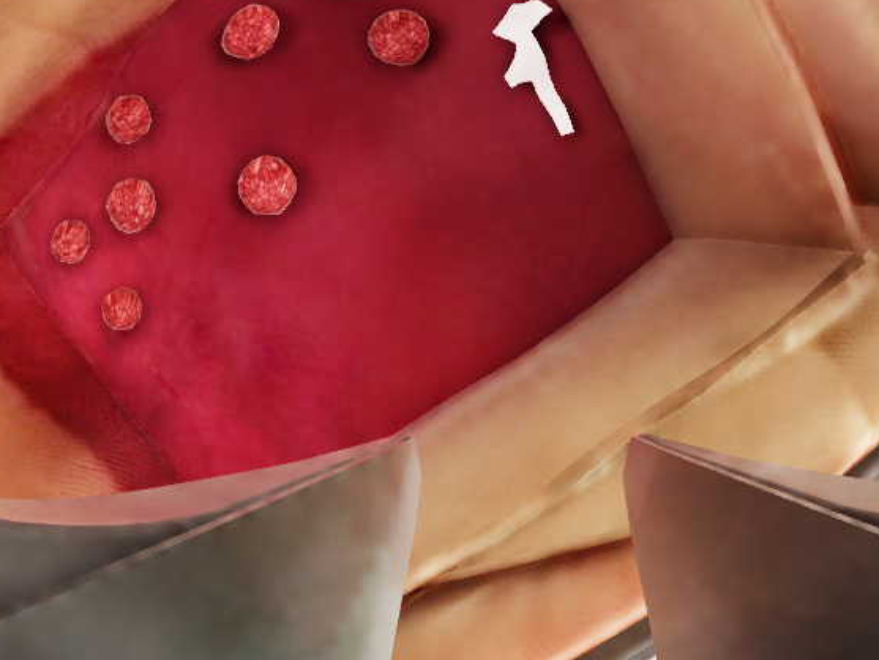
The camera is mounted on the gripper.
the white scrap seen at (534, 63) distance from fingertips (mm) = 233
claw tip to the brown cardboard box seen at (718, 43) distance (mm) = 154
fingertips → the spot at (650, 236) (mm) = 248
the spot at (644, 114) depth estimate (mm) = 251
